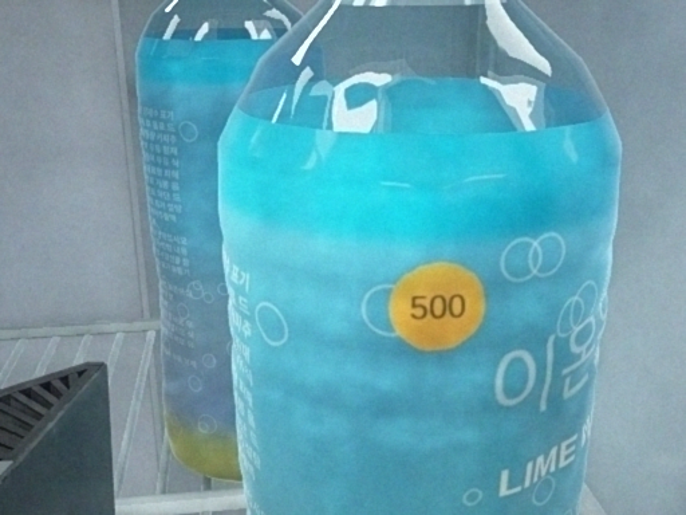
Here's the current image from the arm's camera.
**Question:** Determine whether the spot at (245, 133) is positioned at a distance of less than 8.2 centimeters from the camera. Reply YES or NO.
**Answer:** NO

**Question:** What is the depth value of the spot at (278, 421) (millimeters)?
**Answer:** 118

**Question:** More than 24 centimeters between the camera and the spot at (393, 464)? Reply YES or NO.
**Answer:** NO

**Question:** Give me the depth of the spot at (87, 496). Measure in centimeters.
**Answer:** 11

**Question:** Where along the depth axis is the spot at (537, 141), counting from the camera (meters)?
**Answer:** 0.10

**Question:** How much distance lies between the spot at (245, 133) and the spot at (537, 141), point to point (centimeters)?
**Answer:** 4

